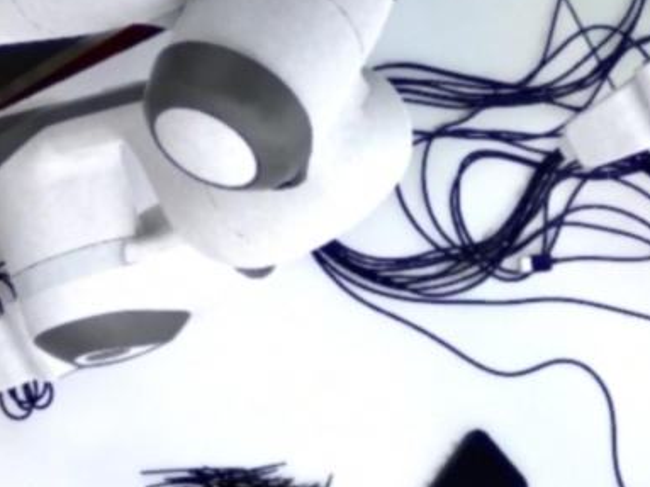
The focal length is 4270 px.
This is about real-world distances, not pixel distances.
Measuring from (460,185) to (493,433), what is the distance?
0.704 ft

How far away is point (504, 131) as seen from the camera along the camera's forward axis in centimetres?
357.4

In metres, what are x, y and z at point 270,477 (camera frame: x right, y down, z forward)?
(-0.042, 0.181, 3.293)

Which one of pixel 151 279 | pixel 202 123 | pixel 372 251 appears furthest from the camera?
pixel 372 251

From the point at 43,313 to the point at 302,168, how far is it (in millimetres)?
375

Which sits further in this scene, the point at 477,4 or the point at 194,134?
the point at 477,4

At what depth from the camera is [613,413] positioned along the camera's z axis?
3550 mm

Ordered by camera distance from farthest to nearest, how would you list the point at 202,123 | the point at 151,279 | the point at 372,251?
the point at 372,251 > the point at 151,279 > the point at 202,123

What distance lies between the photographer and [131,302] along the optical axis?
2.86 m

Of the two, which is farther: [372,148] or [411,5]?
[411,5]

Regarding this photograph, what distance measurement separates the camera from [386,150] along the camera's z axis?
2.60 m

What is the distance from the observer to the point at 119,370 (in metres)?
3.23

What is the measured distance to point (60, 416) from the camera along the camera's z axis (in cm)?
318.2

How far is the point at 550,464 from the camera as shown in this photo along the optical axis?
3490mm

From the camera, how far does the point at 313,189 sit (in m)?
2.60

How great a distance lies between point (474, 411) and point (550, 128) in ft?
0.97

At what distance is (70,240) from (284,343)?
1.690 feet

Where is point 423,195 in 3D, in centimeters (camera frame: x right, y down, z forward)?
(8.1, -3.9, 349.9)

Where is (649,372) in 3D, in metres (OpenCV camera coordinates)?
(0.273, 0.109, 3.600)

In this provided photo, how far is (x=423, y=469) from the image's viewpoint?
11.150 feet

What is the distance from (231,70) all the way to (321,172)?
13.2cm

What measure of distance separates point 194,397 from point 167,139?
77.4cm
